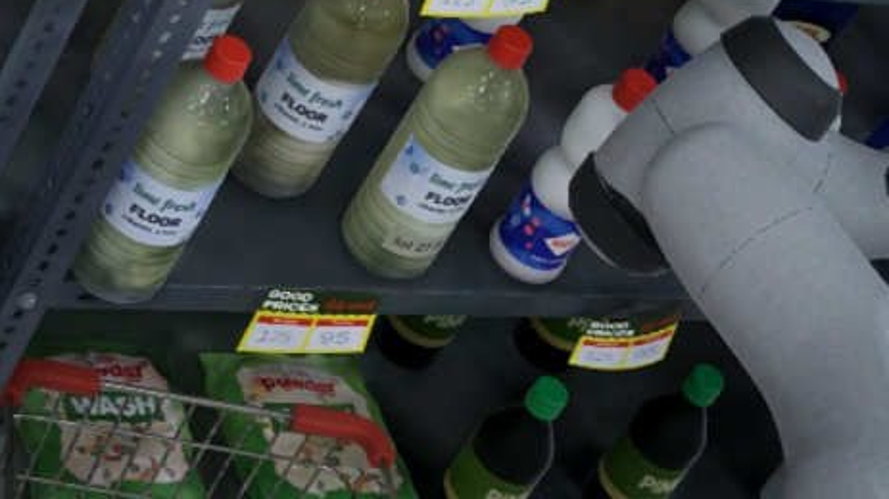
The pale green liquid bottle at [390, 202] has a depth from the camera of 2.5 m.
